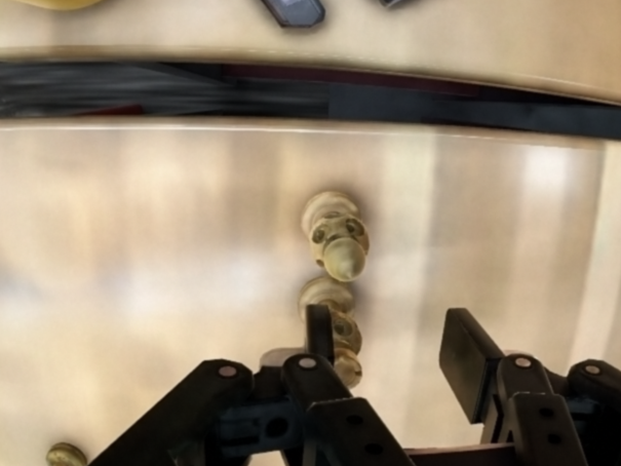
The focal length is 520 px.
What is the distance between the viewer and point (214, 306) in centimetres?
27.3

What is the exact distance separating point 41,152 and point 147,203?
65mm

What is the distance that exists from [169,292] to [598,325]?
0.844 feet

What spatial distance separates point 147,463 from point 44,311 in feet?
0.746

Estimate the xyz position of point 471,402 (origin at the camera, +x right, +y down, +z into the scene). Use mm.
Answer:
(45, 48, 137)

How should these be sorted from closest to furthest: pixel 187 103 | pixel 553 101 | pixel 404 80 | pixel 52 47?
pixel 52 47 → pixel 553 101 → pixel 404 80 → pixel 187 103

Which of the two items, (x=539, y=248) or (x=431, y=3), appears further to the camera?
(x=539, y=248)

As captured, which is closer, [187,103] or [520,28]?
[520,28]

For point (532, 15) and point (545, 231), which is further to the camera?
point (545, 231)

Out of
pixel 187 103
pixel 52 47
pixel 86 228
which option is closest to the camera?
pixel 52 47

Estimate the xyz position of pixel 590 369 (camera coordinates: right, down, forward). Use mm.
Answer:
(71, 35, 117)

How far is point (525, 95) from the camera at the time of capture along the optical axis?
714mm

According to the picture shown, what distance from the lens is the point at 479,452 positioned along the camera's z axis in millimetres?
93

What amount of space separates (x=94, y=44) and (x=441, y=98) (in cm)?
101.3

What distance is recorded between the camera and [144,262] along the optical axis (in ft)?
0.870

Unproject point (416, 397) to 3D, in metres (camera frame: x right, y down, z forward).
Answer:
(0.062, 0.097, 0.293)

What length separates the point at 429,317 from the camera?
28.1cm

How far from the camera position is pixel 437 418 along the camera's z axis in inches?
11.73

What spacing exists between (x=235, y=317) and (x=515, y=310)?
15.8cm

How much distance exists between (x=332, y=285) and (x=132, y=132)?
0.127m

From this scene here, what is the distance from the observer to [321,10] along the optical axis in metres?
0.226

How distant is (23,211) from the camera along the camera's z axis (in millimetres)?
255

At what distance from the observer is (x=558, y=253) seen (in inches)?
10.84
